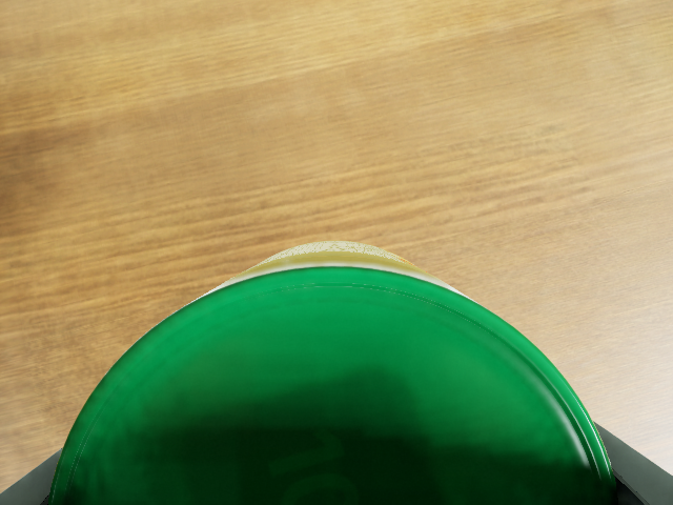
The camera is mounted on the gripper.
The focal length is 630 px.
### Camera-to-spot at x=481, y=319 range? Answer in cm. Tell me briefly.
Close to 7.0 centimetres.

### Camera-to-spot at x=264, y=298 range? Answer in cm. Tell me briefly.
Close to 7.0 centimetres.

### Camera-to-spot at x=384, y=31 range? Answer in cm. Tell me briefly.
Close to 34.1 centimetres.

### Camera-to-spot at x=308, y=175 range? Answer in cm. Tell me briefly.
Close to 33.1 centimetres.

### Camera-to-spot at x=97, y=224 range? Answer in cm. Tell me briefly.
Close to 32.5 centimetres.

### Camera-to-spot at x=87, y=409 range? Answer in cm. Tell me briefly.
Close to 7.1 centimetres.

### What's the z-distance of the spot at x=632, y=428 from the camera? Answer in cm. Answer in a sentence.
I'd estimate 32.1 centimetres.

